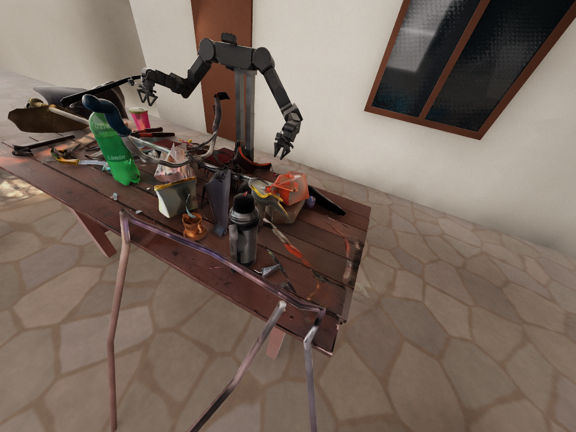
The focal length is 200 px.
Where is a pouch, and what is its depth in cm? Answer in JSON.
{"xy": [167, 193], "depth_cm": 74.0}
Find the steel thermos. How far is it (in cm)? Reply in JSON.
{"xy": [241, 244], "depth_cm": 60.0}
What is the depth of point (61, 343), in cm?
105.1
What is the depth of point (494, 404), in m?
1.126
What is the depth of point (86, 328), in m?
1.118
